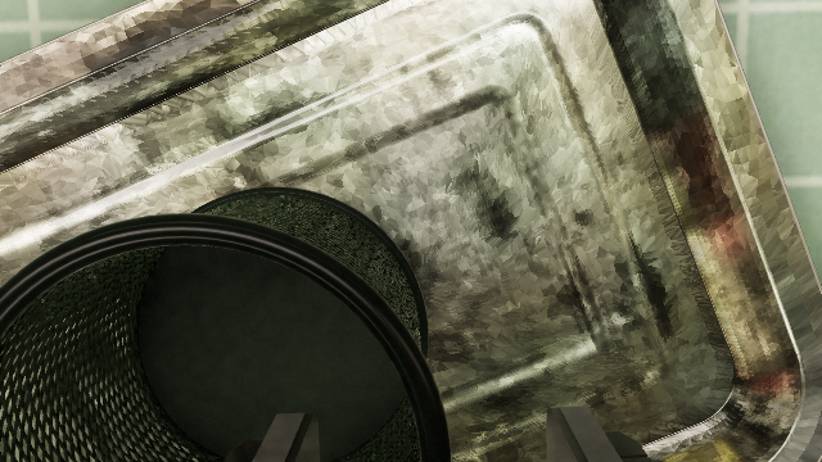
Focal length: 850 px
Distance from the claw tips to the spot at (7, 241) is estimated at 6.0 inches.
Centering the tool tip on the black mesh pen holder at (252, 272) calls for a sideways translation of 1.9 inches left.
Relative to the gripper's fingertips, the spot at (326, 308) is positioned 1.1 inches left, 0.4 inches up and 3.5 inches forward.
In this image, the depth of the black mesh pen holder is roughly 9.3 inches.
Only counting the approach direction, the spot at (89, 415) is forward of the fingertip plane by 2.0 inches.
The up/down move of the end effector in its own frame that lines it up with the black mesh pen holder is 0.8 inches up.
Aligning the TCP with the spot at (89, 415) requires a shift to the left.
